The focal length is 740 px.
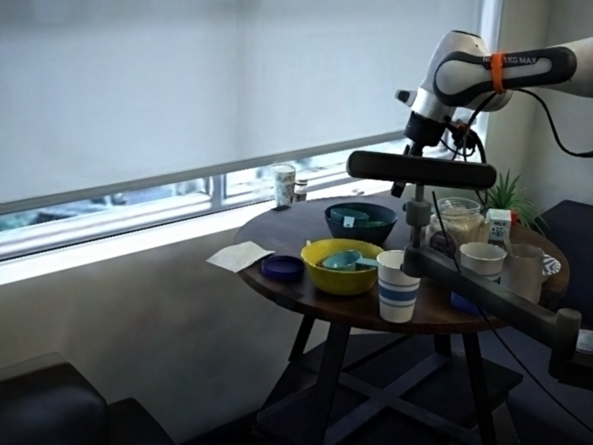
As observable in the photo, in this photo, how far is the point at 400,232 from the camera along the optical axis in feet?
5.901

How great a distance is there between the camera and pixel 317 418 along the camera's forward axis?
1.630m

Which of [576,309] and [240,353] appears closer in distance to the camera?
[240,353]

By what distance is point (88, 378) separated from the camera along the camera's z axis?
2171mm

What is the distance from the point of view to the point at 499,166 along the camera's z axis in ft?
10.579

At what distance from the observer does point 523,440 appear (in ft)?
7.889

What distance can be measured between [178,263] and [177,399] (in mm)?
482

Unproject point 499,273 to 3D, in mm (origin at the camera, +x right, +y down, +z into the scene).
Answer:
(382, 95, 1387)

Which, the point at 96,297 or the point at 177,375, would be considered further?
the point at 177,375

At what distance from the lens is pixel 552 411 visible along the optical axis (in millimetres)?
2337

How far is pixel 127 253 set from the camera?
7.003ft

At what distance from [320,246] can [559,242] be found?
1.706 metres

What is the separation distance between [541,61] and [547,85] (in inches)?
1.68

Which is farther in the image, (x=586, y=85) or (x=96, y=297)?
(x=96, y=297)

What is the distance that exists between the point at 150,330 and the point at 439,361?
0.877m

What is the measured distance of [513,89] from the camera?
1299mm

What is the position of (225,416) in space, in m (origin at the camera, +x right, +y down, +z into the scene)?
(-0.250, 0.678, 2.579)

